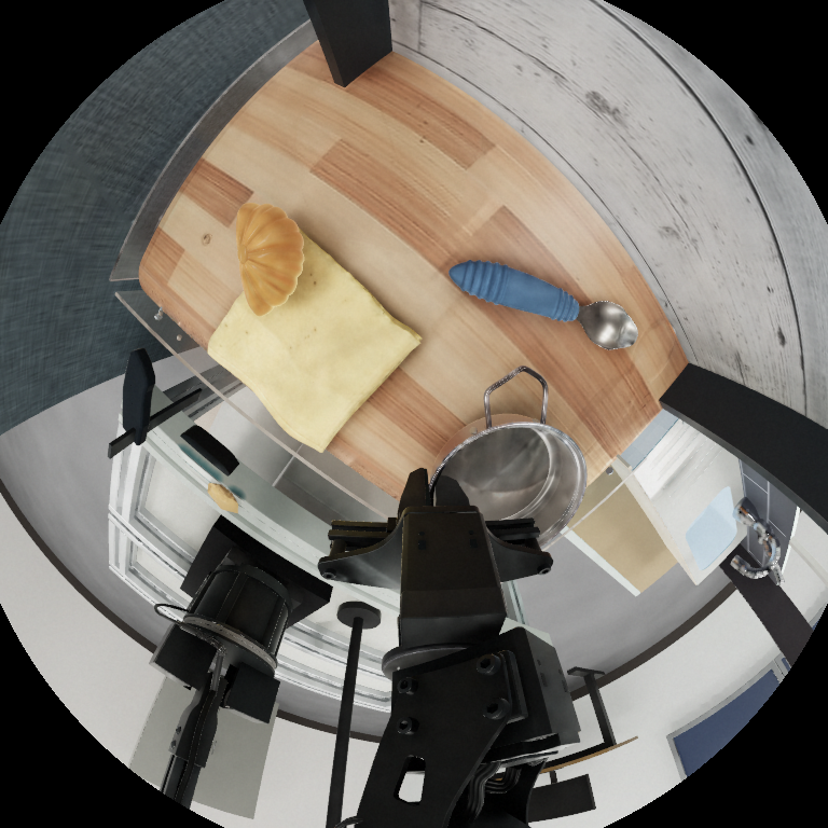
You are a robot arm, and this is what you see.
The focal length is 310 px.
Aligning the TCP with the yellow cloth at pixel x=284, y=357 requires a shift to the left.
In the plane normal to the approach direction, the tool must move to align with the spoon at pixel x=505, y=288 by 0.040 meters right and 0.113 meters up.
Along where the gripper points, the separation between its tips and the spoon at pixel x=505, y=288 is 0.020 meters.
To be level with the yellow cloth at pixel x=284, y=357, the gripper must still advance 0.031 meters.
